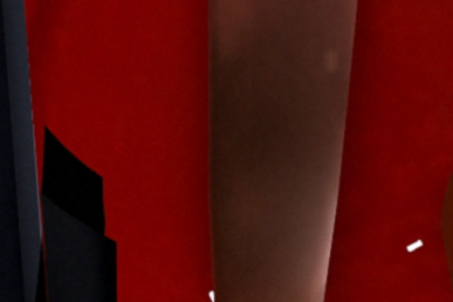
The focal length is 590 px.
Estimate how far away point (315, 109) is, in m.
0.11
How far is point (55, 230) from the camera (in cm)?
1.7
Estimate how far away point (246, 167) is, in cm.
11.2
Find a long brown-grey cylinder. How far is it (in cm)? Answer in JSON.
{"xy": [270, 13], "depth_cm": 10.4}
